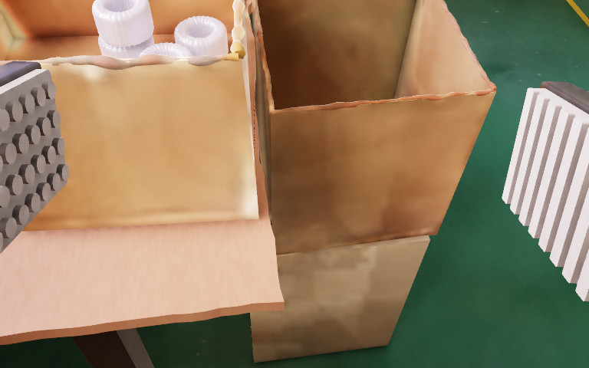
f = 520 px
Judging by depth only, is the surface at (x=554, y=94) nearer to the viewer than the surface at (x=334, y=142)? Format: JSON
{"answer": true}
Judging by depth only, is the surface at (x=583, y=252) nearer to the viewer than the surface at (x=50, y=242)? Format: JSON
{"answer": true}
Judging by depth only, is the surface at (x=222, y=153) nearer to the viewer than the surface at (x=308, y=316)? Format: JSON
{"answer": true}
From the camera, how far is the surface at (x=383, y=213) in cm? Format: JSON
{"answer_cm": 80.0}
Measure the straight-line distance from the surface at (x=308, y=316) to the surface at (x=383, y=213). In cm, please. Format: JSON
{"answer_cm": 32.5}
